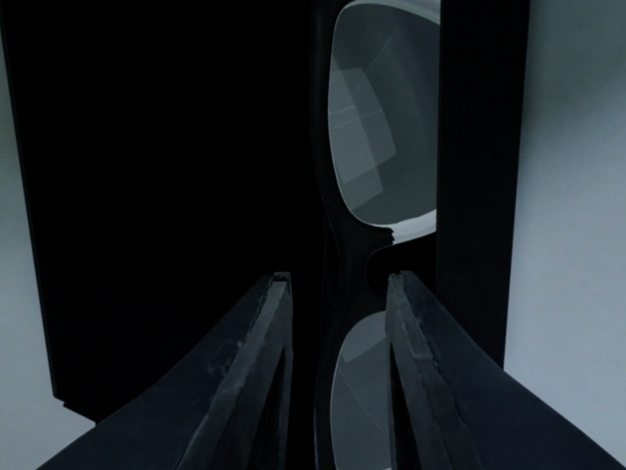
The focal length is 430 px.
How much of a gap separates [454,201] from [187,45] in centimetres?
7.5

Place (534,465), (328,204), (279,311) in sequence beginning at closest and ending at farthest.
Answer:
1. (534,465)
2. (279,311)
3. (328,204)

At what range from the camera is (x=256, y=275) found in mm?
122

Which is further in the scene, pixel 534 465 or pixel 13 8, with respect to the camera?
pixel 13 8

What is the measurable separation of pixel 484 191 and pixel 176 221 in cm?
7.6

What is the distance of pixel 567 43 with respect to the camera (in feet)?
0.351

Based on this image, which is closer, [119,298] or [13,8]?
[13,8]

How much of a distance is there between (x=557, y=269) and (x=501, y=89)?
0.057m

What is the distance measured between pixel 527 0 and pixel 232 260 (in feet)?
0.307

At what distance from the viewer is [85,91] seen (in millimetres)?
96

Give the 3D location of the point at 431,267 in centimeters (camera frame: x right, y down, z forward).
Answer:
(3.3, 0.9, 11.8)

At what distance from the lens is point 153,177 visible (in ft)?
0.360

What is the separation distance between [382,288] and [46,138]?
8.5 cm

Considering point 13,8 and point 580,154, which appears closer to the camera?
point 13,8

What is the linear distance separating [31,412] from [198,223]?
0.084 metres

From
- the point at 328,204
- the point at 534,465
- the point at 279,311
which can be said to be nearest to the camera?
the point at 534,465

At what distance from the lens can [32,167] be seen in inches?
3.47

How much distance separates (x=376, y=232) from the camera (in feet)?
0.323

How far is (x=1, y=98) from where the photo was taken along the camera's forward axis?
12.4cm

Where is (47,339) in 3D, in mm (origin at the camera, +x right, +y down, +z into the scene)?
(-54, 22, 93)

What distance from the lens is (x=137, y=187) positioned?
0.107 metres

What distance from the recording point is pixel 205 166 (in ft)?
0.383

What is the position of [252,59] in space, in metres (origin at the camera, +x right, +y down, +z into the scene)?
(-0.015, -0.044, 0.112)
